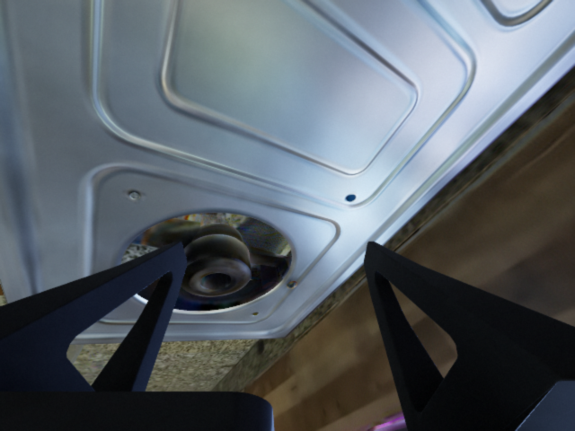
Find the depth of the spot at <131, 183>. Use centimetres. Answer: ~15.2 centimetres.
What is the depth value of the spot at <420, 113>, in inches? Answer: ~6.4 inches.
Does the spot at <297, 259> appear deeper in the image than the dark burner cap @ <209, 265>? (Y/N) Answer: Y.
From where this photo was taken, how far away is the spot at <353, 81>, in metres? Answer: ~0.137 metres.
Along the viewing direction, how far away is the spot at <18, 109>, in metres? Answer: ~0.112 metres.
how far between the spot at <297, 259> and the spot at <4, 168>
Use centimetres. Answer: ~21.6 centimetres.
